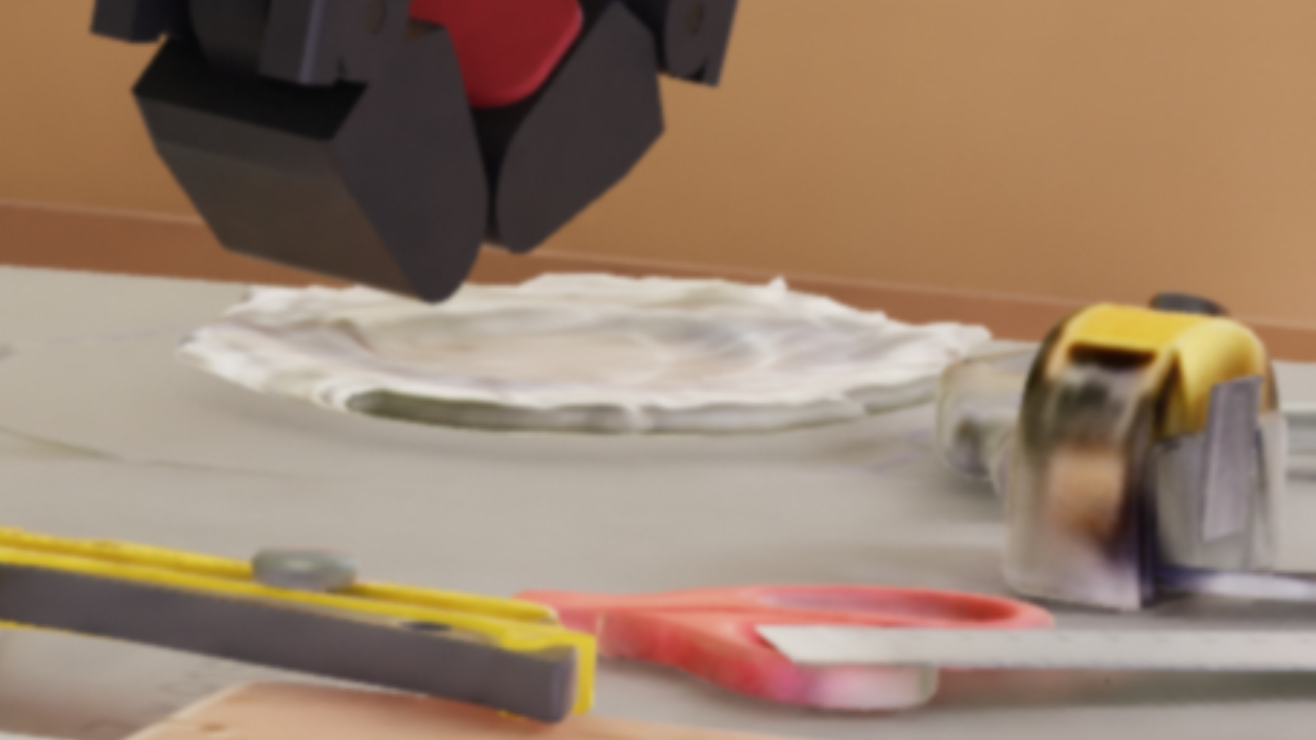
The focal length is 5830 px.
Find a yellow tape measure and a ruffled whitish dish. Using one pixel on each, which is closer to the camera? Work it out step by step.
Yellow tape measure: at (1112, 502), depth ≈ 118.6 cm
Ruffled whitish dish: at (346, 361), depth ≈ 139.9 cm
Comparison: 118.6 < 139.9
Closer: yellow tape measure
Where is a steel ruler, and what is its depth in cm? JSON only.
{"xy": [1127, 652], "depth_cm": 111.8}
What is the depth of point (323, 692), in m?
1.03
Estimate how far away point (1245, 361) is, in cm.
121.2
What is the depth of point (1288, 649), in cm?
113.0
